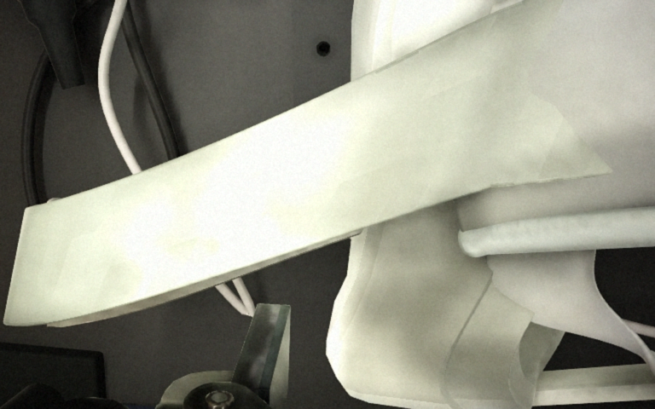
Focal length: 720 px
Prompt: Please find the distance between point column 570, row 346 and the gripper's fingertips.
(1) 3 inches
(2) 6 inches
Response: 2

Prompt: Please find the distance between point column 578, row 383 and the gripper's fingertips.
(1) 10 inches
(2) 3 inches
(3) 5 inches
Response: 2

Prompt: Say whether I should move up or down, in my camera's view, to point at point column 536, row 59.
(1) down
(2) up
Response: 2

